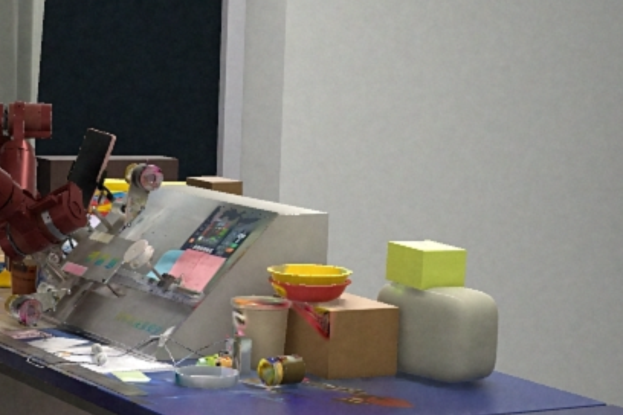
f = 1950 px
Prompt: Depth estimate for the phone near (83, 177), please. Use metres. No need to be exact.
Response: 3.8 metres.

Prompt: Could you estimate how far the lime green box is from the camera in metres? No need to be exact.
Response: 3.2 metres.

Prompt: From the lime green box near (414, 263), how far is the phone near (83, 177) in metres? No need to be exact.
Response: 0.8 metres.

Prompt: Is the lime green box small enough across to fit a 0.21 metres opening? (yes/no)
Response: Yes.

